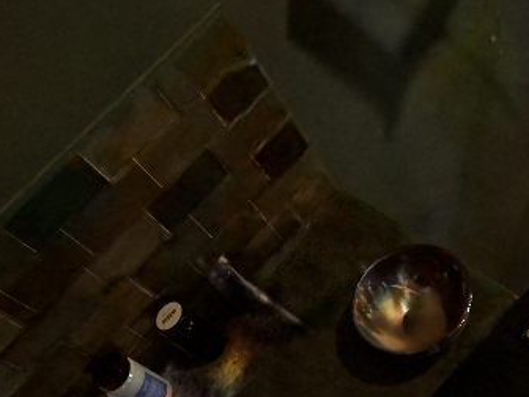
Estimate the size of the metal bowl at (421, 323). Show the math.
Real size ~ 12.1 cm
Opposite edges: (351, 300), (470, 300)
Apparent size = 470 - 351 = 119 px
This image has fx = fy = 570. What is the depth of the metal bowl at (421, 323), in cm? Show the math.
Depth = focal length * real size / apparent size = 570 * 12.1 / 119 = 58.0 cm
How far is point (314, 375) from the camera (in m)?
0.637
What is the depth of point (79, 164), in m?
0.550
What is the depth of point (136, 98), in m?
0.551
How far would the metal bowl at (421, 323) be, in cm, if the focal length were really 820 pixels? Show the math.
Depth = focal length * real size / apparent size = 820 * 12.1 / 119 = 83.4 cm
